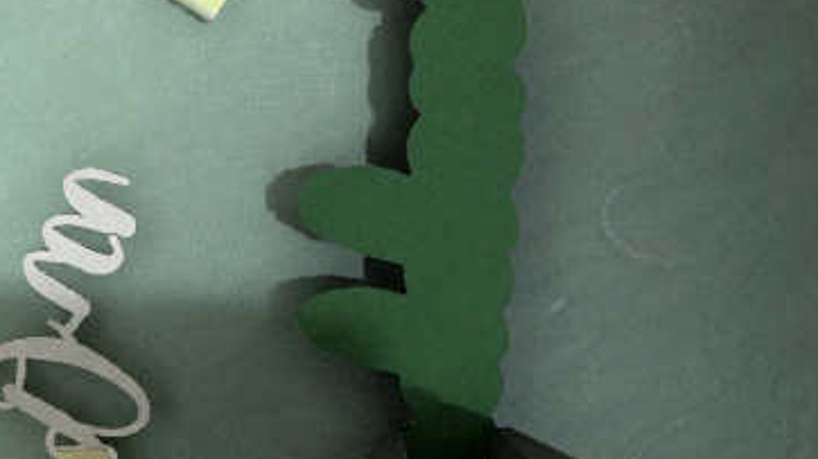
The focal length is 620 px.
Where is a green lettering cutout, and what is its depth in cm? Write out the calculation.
Pixel: (441, 351)
Endpoints: (300, 188), (516, 216)
Apparent span = sqrt((516 - 300)^2 + (216 - 188)^2) = 218 px
Actual span ≈ 2.7 cm
Depth = focal length * actual span / apparent span = 620 * 2.7 / 218 = 7.7 cm
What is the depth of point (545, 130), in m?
0.081
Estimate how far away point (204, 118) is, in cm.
8.0
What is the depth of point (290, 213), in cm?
8.3
